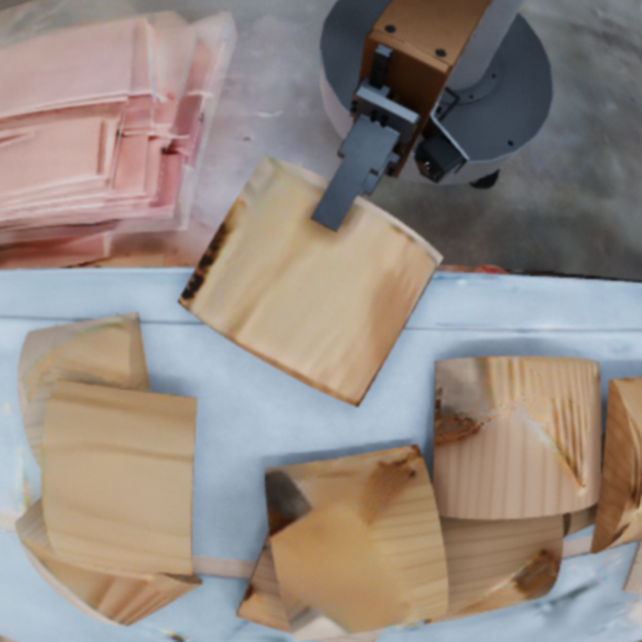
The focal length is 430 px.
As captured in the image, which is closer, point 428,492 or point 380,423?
point 428,492

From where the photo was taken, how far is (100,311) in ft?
0.90

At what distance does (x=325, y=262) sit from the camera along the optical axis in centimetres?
23.3

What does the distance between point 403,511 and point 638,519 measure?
0.544 ft

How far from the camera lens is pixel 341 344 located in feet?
0.78

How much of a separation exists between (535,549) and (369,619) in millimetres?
122

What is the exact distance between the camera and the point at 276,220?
236mm

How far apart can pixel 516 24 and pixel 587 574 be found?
108.0cm

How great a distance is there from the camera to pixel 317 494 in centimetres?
23.9

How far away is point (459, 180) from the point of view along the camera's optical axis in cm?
89.3

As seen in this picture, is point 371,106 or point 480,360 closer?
point 371,106

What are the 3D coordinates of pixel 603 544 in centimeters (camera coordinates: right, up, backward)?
(18.8, -15.4, -21.8)

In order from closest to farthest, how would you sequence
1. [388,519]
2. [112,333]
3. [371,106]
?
1. [371,106]
2. [388,519]
3. [112,333]

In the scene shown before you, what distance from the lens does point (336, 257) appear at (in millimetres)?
233

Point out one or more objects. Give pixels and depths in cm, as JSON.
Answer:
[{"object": "pink board", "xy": [24, 87], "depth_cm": 81.6}, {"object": "wooden block", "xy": [317, 275], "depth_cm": 23.3}]

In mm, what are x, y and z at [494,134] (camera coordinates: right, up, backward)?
(354, 383, -774)

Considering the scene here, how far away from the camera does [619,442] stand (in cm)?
22.1

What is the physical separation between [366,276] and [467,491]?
141mm
